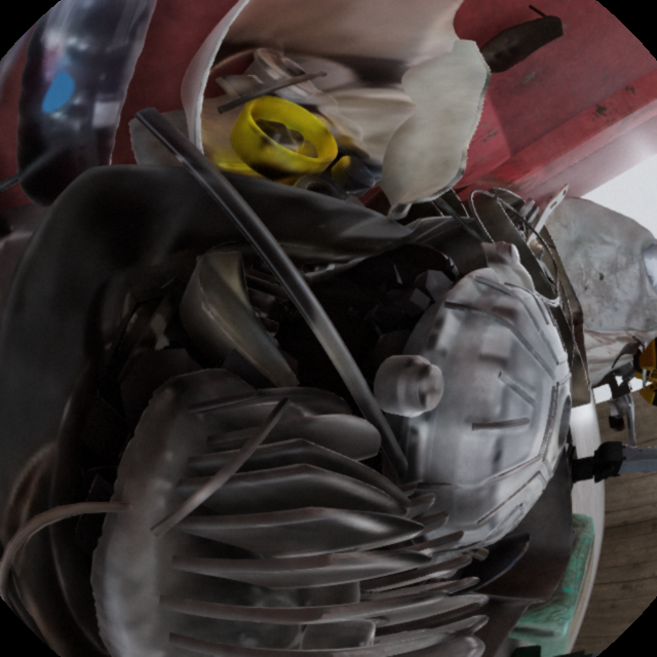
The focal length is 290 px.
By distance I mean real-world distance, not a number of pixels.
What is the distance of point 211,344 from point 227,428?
0.042 metres

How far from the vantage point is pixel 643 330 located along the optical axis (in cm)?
41.0

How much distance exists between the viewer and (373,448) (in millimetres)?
81

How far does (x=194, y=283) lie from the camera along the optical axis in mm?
97

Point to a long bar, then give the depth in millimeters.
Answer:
[225, 196], 71 millimeters

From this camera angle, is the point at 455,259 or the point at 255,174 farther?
the point at 455,259

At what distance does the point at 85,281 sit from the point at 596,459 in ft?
3.024

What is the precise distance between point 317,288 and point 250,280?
0.053 meters

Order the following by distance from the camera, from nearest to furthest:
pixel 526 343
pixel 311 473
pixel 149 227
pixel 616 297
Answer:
pixel 311 473, pixel 149 227, pixel 526 343, pixel 616 297

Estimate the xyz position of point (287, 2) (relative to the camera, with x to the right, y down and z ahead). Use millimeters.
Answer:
(-21, -167, 81)

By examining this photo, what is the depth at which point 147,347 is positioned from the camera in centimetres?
10.6

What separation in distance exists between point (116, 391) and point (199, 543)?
7.5 cm

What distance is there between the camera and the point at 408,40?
10.5 centimetres

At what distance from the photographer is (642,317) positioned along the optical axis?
0.406m

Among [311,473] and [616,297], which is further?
[616,297]

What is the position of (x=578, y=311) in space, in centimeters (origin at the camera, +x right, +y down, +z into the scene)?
(49.6, -3.4, 43.0)

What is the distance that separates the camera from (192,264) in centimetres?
12.3

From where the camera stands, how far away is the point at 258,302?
0.517 ft

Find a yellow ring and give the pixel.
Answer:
(279, 137)
